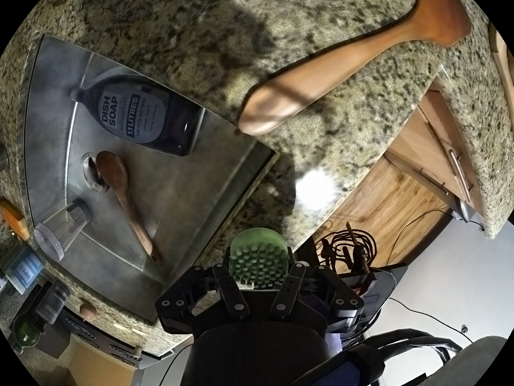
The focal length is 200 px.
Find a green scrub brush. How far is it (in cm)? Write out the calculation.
Location: (250, 257)
Endpoints: (230, 263), (288, 252)
Apparent size = √((288 − 230)² + (263 − 252)²) = 59 px
Physical size ≈ 5.5 cm
Distance = focal length × physical size ÷ apparent size = 200 × 5.5 ÷ 59 = 18.6 cm
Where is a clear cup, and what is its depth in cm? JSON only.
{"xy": [57, 231], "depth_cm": 27.6}
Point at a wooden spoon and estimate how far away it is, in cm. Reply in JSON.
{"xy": [116, 181], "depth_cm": 34.3}
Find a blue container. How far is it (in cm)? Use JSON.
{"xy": [42, 266], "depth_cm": 29.5}
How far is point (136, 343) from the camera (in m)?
0.481
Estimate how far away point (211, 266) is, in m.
0.166
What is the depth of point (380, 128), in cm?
16.2
